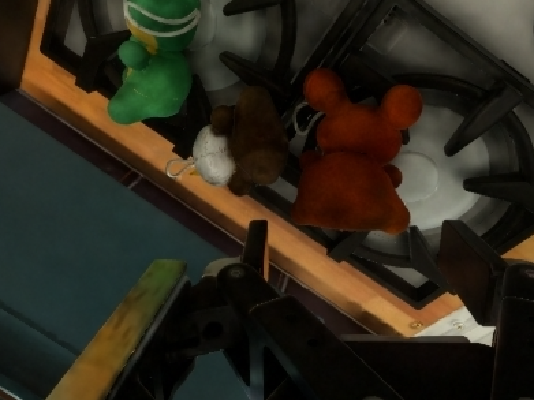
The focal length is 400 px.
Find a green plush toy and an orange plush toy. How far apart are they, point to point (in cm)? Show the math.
Green plush toy: at (156, 2), depth ~ 17.0 cm
Orange plush toy: at (351, 154), depth ~ 17.4 cm
Gap across the image ~ 10.5 cm
Depth gap = 17.4 - 17.0 = 0.4 cm
Straight-line distance = sqrt(gap across the image**2 + depth gap**2) = sqrt(10.5**2 + 0.4**2) = 10.5 cm
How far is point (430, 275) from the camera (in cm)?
22.8
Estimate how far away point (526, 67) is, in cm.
18.2
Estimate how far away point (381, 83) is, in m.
0.182
